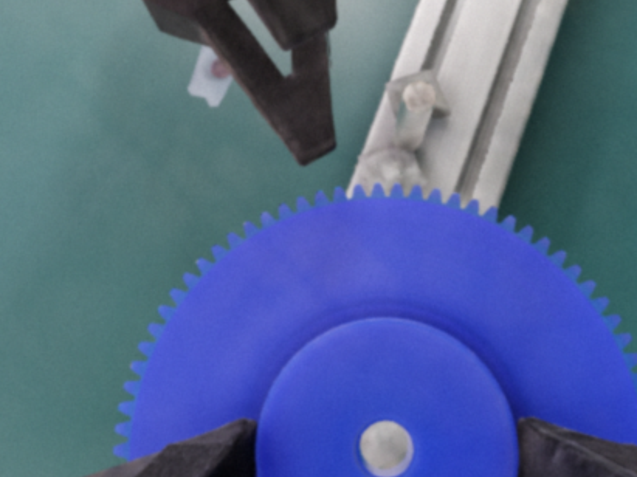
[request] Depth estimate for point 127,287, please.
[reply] 34.2 cm
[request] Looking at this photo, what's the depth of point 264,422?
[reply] 16.7 cm
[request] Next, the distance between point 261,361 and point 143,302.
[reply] 17.3 cm
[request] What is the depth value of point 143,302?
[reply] 34.0 cm
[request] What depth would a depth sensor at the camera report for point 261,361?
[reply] 18.0 cm
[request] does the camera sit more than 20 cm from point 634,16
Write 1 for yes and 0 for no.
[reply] 1
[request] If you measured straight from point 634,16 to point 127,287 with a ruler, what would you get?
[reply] 26.5 cm
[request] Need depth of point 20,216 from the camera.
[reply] 34.9 cm
